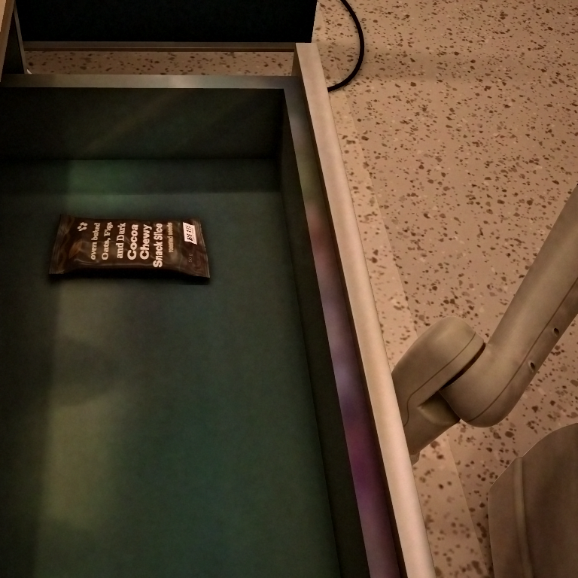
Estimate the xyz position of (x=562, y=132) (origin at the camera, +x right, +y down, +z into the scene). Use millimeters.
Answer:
(610, -348, 1901)

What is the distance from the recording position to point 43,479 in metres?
0.588

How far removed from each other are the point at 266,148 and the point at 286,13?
4.033 ft

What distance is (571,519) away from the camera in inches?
40.34

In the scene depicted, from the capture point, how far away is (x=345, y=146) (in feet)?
5.907

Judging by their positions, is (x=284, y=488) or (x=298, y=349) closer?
(x=284, y=488)

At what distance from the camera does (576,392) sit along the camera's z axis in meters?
1.465

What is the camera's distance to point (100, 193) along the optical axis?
761 mm

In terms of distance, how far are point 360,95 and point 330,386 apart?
4.690 ft

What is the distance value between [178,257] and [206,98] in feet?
0.483

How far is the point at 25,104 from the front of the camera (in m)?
0.729

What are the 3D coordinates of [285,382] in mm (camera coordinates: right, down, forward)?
(-3, 72, 657)

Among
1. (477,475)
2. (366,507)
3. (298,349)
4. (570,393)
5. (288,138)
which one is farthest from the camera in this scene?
(570,393)

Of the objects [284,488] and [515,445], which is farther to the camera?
[515,445]

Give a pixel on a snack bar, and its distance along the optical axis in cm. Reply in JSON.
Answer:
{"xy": [80, 248], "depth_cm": 70.2}

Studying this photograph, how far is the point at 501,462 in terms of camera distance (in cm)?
136.5

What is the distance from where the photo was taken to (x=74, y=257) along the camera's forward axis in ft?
2.280

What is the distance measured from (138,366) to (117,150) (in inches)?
9.08
